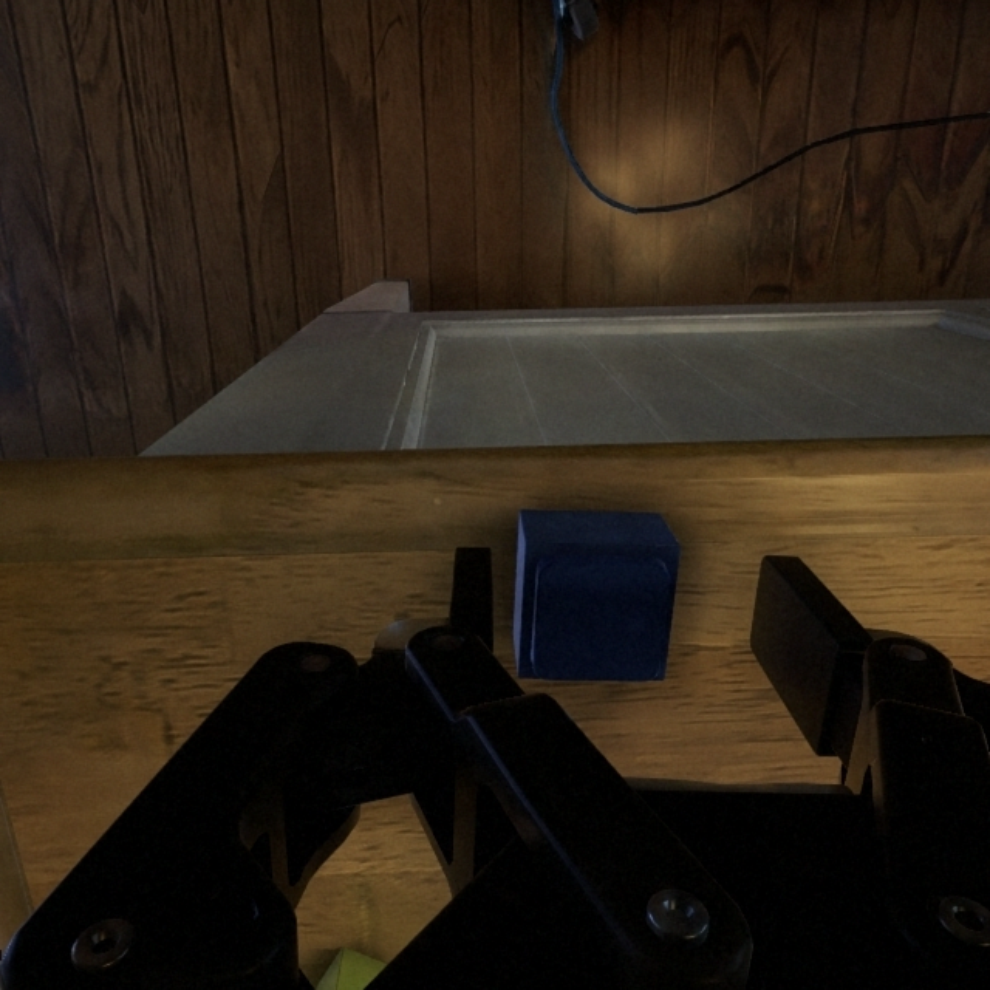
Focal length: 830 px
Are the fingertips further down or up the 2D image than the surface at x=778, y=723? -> up
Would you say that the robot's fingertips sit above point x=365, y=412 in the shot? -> no
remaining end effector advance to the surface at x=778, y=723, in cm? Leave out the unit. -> 1.9
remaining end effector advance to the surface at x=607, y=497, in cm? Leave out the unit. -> 2.1
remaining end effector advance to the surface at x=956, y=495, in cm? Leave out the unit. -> 2.2
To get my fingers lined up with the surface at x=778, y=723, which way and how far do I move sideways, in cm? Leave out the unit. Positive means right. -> 4.5
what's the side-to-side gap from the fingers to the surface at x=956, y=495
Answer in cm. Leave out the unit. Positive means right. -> 8.0
